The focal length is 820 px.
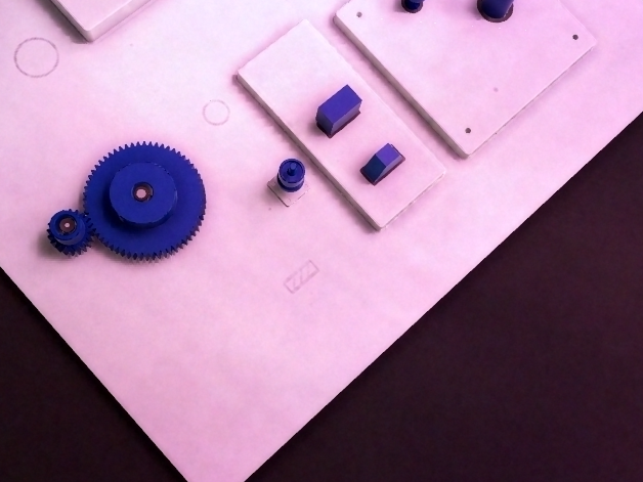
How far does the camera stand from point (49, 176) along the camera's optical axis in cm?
43.5

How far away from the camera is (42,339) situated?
0.421m

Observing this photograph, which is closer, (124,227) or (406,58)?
(124,227)

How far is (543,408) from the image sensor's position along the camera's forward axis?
43.7 centimetres

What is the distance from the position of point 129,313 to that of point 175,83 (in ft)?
0.424

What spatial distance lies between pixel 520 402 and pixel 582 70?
0.652 feet

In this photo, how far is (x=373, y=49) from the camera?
0.460 meters

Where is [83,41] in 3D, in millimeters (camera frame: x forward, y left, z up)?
(454, 130, 109)

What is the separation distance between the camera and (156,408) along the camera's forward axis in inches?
16.23

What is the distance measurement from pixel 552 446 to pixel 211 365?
0.614 ft

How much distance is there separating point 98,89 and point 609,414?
1.082 ft

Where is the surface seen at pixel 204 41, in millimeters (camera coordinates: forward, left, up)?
(461, 65, 111)

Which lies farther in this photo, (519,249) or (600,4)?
(600,4)

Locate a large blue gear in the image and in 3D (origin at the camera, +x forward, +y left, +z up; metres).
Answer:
(121, 177), at (0.417, 0.101, 0.032)

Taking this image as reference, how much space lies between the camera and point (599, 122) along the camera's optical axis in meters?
0.473

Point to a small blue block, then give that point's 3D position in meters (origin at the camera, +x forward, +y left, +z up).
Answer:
(388, 157), at (0.428, -0.035, 0.044)

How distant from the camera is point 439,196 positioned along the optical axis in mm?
453

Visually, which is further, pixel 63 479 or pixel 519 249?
pixel 519 249

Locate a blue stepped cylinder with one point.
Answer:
(293, 175)

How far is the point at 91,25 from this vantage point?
44.2cm
